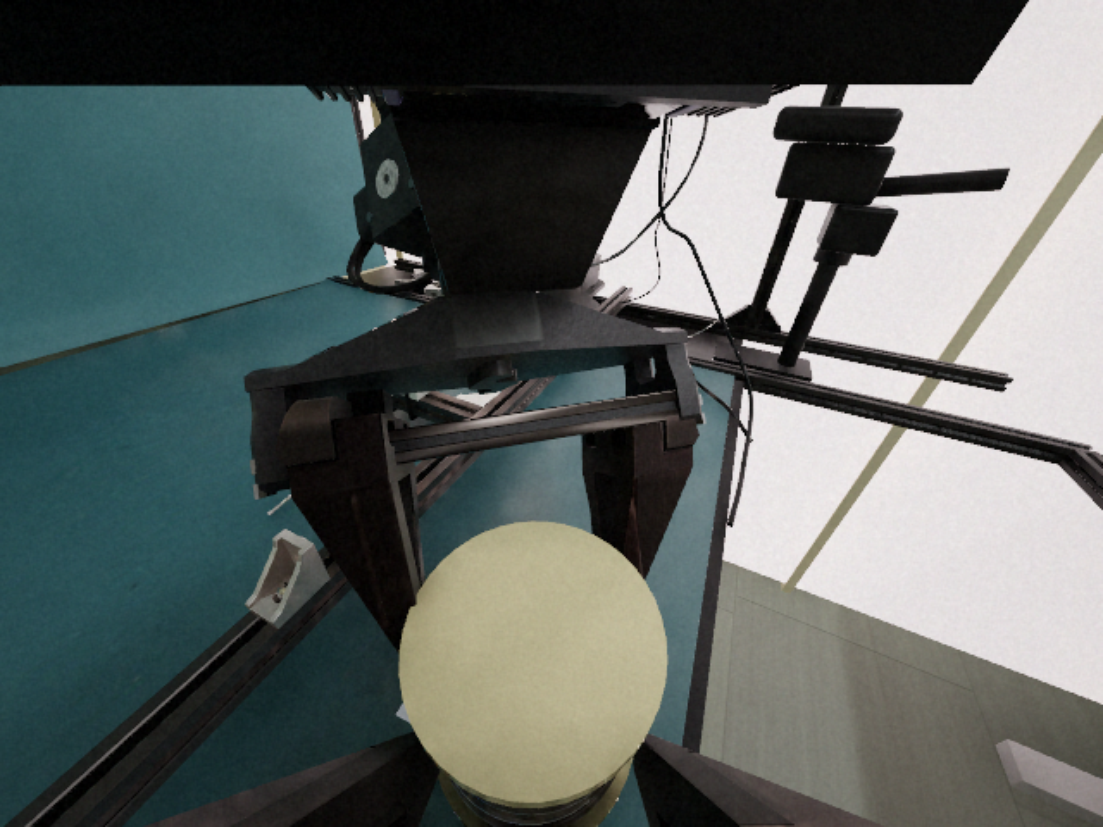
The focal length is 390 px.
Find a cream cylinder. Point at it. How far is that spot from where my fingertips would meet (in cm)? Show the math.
Where the fingertips would meet: at (532, 742), depth ≈ 12.2 cm
Cream cylinder: at (555, 622), depth ≈ 12.1 cm
Ahead = object depth - fingertip depth = 12.1 - 12.2 = -0.1 cm
Right of the fingertips ≈ 0.7 cm
Down from the fingertips ≈ -3.8 cm
Distance = sqrt(ahead^2 + right^2 + down^2) = sqrt((-0.1)^2 + 0.7^2 + (-3.8)^2) = 3.9 cm
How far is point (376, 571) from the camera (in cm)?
11.7
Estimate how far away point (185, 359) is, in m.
0.448
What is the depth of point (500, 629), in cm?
11.9
